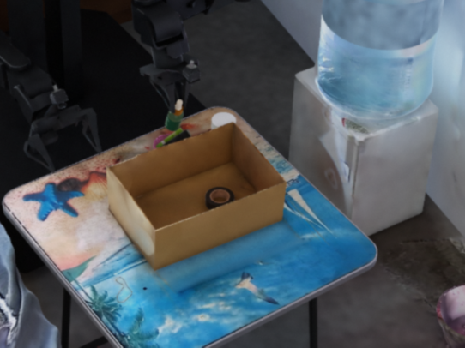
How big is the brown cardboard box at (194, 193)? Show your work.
True size ~ 32.2 cm
Edge pixels: (119, 222), (271, 164)
Size in the image = sqrt((271 - 119)**2 + (222 - 164)**2) = 163 px
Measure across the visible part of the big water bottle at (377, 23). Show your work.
True size ~ 26.4 cm
Edge pixels: (321, 17), (438, 31)
Size in the image = sqrt((438 - 321)**2 + (31 - 17)**2) = 118 px
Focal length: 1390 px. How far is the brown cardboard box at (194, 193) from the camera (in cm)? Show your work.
Distance from the camera = focal length * true size / size in the image = 1390 * 32.2 / 163 = 274.6 cm
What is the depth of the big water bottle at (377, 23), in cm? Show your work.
Distance from the camera = focal length * true size / size in the image = 1390 * 26.4 / 118 = 311.0 cm
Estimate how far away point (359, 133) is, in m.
3.191
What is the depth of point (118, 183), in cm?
269.8
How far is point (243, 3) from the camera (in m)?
4.150
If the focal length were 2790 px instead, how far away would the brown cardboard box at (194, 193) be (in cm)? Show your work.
Distance from the camera = focal length * true size / size in the image = 2790 * 32.2 / 163 = 551.2 cm
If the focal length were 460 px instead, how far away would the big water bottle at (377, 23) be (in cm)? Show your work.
Distance from the camera = focal length * true size / size in the image = 460 * 26.4 / 118 = 102.9 cm
